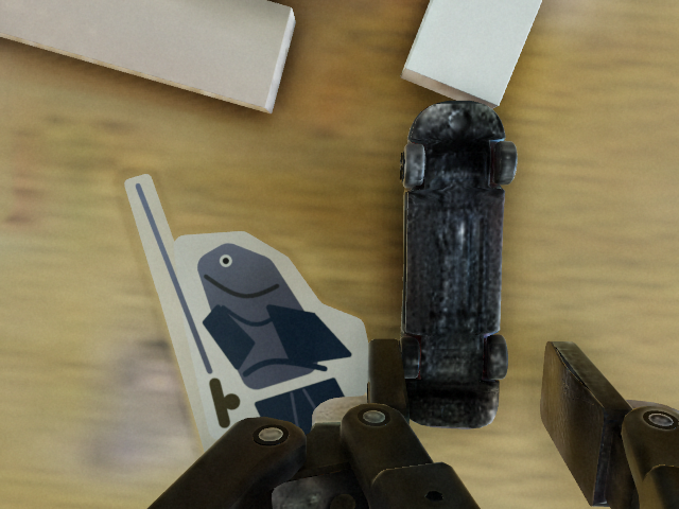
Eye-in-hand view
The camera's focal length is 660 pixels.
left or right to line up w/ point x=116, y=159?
Left
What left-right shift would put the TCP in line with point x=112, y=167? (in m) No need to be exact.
Left 0.09 metres
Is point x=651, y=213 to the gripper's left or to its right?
Right
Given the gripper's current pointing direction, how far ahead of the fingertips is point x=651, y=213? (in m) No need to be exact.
0.02 metres
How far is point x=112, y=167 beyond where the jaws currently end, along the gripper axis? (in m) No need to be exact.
0.02 metres
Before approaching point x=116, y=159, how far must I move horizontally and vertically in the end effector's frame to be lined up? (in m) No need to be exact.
Left 0.09 metres / up 0.05 metres
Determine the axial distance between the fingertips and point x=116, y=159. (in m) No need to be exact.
0.02 metres
